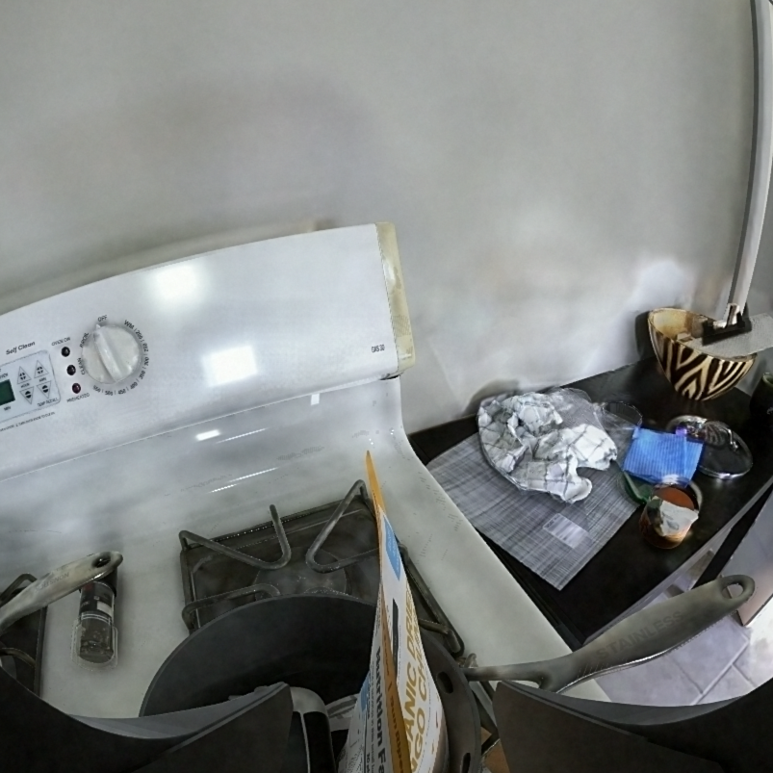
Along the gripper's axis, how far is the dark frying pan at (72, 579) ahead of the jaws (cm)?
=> 13.0 centimeters
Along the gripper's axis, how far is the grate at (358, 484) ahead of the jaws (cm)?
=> 33.6 centimeters
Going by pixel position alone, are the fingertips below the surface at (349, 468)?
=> yes
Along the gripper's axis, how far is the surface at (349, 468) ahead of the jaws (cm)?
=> 40.6 centimeters
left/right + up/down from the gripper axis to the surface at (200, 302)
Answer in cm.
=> 16.6 centimeters to the left and 9.4 centimeters up
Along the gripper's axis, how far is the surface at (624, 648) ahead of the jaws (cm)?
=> 4.9 centimeters
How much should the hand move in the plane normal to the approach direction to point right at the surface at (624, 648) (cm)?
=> 11.2 centimeters to the right and 4.7 centimeters down
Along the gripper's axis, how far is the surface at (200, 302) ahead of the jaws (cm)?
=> 31.1 centimeters
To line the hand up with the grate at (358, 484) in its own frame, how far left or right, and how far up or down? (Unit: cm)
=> 2.5 centimeters to the left and 9.6 centimeters down
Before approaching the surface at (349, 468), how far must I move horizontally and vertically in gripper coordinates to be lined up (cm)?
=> 3.8 centimeters to the left and 10.8 centimeters down
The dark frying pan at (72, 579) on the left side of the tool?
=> yes
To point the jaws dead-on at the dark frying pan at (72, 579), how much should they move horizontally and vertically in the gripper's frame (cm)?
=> 22.5 centimeters to the left and 8.0 centimeters down
